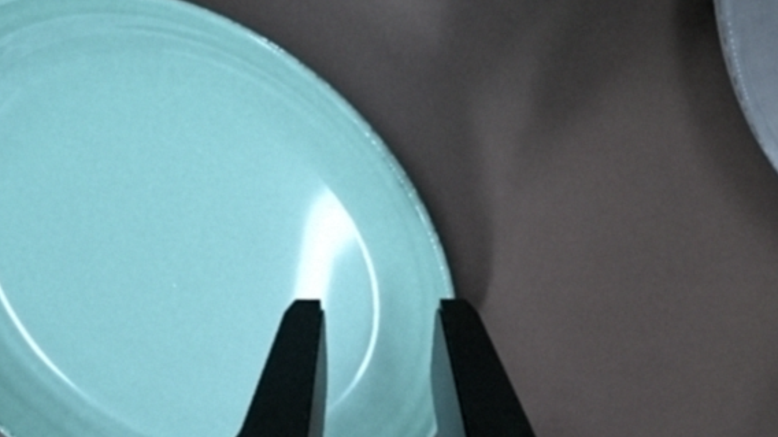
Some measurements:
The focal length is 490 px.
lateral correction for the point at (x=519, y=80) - right
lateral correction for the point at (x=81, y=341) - left
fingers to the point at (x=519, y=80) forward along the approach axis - 5.7 cm
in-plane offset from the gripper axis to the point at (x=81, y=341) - left: 11.9 cm and down: 6.8 cm
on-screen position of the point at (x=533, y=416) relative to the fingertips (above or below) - below
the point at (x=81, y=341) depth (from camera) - 20.1 cm
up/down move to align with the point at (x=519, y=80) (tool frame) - up: 4.2 cm
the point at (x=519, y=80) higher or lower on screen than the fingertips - higher
